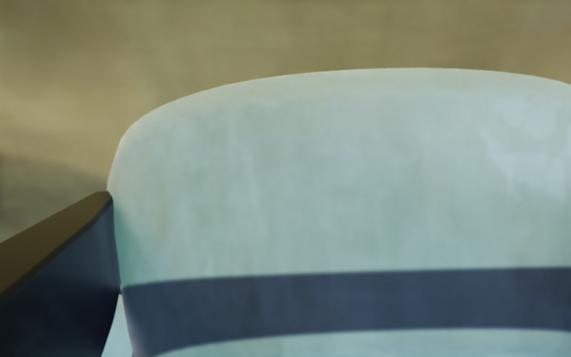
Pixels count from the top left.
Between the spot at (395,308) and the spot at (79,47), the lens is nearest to the spot at (395,308).
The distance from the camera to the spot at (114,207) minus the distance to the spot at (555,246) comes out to 0.020 m.
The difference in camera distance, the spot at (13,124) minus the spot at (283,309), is 0.104 m.
